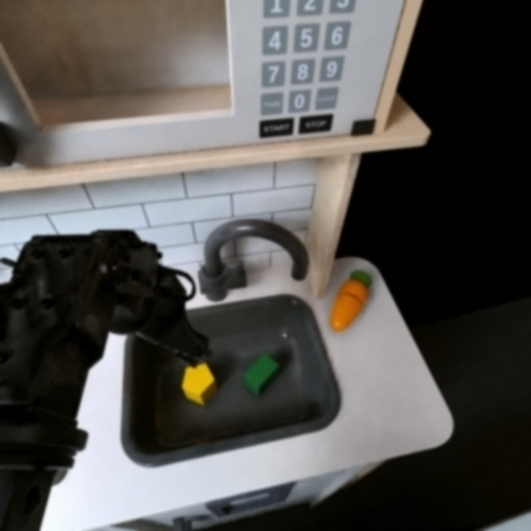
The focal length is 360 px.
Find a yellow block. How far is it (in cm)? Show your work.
Location: (192, 384)
Edge pixels: (184, 391), (213, 377)
Apparent span = sqrt((213 - 184)**2 + (391 - 377)**2) = 32 px
Physical span ~ 4.1 cm
Distance = focal length * physical span / apparent span = 360 * 4.1 / 32 = 46.1 cm
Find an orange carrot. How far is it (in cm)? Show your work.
Location: (348, 299)
Edge pixels: (337, 295), (362, 307)
Apparent span = sqrt((362 - 337)**2 + (307 - 295)**2) = 28 px
Physical span ~ 3.5 cm
Distance = focal length * physical span / apparent span = 360 * 3.5 / 28 = 45.0 cm
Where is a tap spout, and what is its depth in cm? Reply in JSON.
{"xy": [250, 229], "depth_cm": 38.4}
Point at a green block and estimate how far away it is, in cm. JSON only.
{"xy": [264, 377], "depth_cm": 45.1}
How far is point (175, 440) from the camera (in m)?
0.439
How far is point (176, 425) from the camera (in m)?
0.450
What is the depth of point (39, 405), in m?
0.129
